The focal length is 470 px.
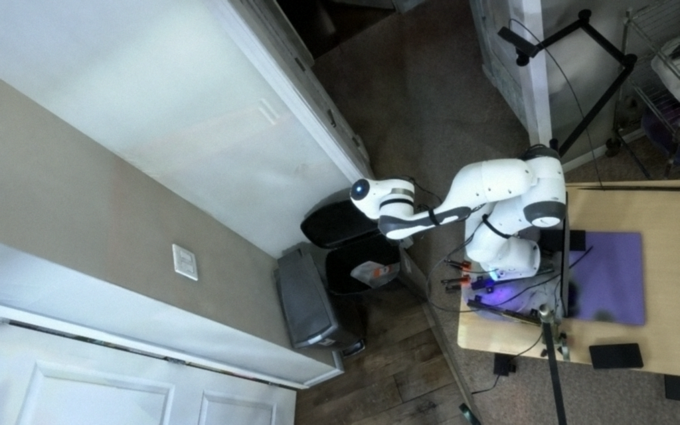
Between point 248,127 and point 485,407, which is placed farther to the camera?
point 485,407

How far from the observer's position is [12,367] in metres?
1.371

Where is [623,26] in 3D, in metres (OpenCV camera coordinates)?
(1.097, -0.720, 1.834)

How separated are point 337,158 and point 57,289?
114.3 cm

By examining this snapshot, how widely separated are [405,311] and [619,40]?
5.528 ft

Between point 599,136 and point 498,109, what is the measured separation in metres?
0.693

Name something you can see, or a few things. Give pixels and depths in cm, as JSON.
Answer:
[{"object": "black rectangular box", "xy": [630, 359], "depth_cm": 152.7}, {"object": "bar clamp", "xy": [449, 289], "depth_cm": 196.3}, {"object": "dark grey bin", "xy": [298, 301], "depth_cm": 230.7}]

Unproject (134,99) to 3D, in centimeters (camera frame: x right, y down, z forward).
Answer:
(-66.4, -36.6, 153.3)

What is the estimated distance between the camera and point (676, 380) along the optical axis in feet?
6.638

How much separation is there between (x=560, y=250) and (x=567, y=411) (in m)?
0.924

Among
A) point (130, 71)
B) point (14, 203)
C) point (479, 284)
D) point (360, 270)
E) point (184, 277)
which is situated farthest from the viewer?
point (360, 270)

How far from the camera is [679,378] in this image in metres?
2.021

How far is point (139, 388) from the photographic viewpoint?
177.2 cm

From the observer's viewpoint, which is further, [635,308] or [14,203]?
[635,308]

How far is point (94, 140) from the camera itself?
1620mm

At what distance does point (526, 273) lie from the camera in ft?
5.772

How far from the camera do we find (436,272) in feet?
9.029

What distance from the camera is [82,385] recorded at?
5.114ft
